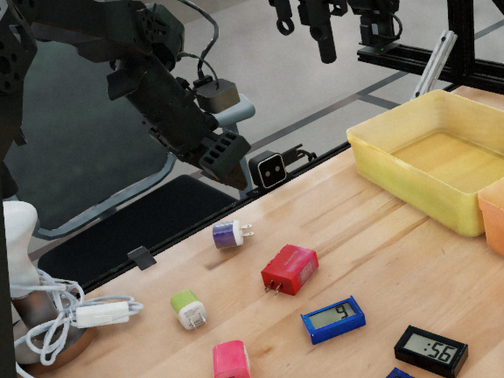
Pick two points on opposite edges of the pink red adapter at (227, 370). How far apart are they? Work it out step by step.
Actual span: about 3.5 cm
Edge pixels: (213, 372), (250, 368)
Span in the image = sqrt((250 - 213)^2 + (372 - 368)^2) = 37 px
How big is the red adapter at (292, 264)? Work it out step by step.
Actual span: about 6.3 cm
Edge pixels: (273, 289), (306, 248)
Span in the image = sqrt((306 - 273)^2 + (289 - 248)^2) = 53 px
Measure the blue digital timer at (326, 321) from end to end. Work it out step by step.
Actual span: about 6.3 cm
Edge pixels: (305, 330), (361, 308)
Span in the image = sqrt((361 - 305)^2 + (330 - 308)^2) = 60 px
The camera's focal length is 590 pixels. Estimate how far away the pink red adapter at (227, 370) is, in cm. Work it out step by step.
Depth = focal length * actual span / span in the image = 590 * 3.5 / 37 = 55.8 cm
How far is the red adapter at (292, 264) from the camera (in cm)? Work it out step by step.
Depth = focal length * actual span / span in the image = 590 * 6.3 / 53 = 70.1 cm
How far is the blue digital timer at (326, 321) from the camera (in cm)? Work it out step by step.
Depth = focal length * actual span / span in the image = 590 * 6.3 / 60 = 62.0 cm
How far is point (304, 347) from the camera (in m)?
0.607
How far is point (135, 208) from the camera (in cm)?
160.0
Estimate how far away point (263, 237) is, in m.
0.786
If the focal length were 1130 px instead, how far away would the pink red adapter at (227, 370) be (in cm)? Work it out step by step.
Depth = focal length * actual span / span in the image = 1130 * 3.5 / 37 = 106.9 cm
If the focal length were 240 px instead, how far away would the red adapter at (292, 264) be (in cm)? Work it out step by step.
Depth = focal length * actual span / span in the image = 240 * 6.3 / 53 = 28.5 cm
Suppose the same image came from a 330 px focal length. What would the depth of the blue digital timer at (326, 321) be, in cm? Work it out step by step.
Depth = focal length * actual span / span in the image = 330 * 6.3 / 60 = 34.6 cm
